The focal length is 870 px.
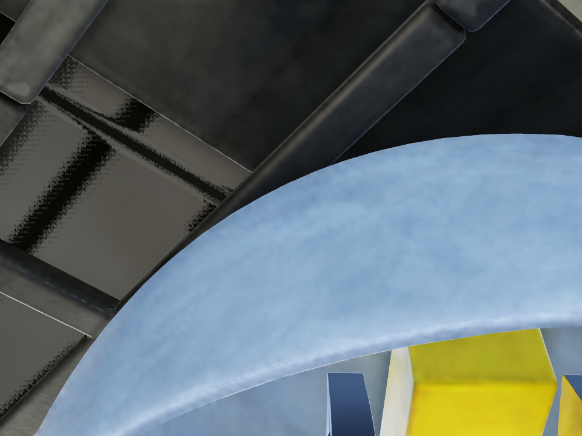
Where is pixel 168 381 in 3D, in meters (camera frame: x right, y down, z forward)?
(-0.014, 0.019, 0.101)

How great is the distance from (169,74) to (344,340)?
11.2 cm

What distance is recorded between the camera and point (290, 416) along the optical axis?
206 mm

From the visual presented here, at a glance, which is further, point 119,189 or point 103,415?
point 119,189

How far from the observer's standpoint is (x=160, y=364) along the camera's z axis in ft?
0.34

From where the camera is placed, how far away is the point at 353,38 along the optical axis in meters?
0.18

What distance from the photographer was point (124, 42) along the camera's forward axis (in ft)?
0.61

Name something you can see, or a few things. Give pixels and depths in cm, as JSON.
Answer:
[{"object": "stove", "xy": [20, 75], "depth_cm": 15.1}]

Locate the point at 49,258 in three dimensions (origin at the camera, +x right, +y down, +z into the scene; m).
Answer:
(-0.074, 0.013, 0.268)

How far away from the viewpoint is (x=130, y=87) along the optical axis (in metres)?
0.19

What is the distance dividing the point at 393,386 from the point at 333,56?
2.79 inches

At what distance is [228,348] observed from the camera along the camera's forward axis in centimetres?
9.9

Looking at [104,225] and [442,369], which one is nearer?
[442,369]

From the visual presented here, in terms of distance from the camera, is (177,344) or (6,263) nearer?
(177,344)

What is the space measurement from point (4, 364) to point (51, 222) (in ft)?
0.23

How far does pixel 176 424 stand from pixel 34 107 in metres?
0.10

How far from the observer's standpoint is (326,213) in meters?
0.11

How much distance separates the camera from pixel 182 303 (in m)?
0.11
